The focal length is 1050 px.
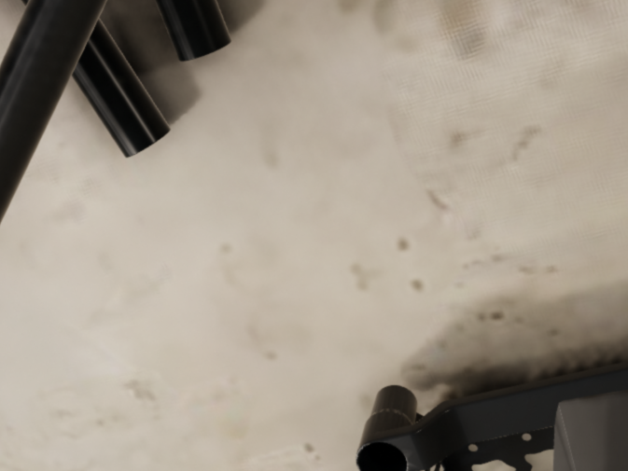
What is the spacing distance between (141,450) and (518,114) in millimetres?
198

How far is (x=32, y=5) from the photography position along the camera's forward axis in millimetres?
263

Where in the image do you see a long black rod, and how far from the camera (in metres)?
(106, 79), 0.327 metres

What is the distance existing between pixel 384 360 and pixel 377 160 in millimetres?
75

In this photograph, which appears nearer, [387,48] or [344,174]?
[387,48]

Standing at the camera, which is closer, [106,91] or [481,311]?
[106,91]

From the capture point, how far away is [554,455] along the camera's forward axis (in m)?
0.090

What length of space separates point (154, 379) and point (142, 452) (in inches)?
1.40

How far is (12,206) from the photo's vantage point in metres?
0.375

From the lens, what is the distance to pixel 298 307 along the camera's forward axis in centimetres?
36.9

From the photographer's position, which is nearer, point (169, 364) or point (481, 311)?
point (481, 311)

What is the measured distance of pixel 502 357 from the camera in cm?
36.1

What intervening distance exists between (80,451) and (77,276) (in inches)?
3.11

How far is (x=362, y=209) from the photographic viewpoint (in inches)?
13.70

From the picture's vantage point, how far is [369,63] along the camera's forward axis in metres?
0.326

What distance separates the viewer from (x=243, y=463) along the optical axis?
1.323 feet

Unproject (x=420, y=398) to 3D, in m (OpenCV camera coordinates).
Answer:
(0.038, 0.058, 0.375)

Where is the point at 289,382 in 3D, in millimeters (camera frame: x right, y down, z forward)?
(-9, 53, 383)
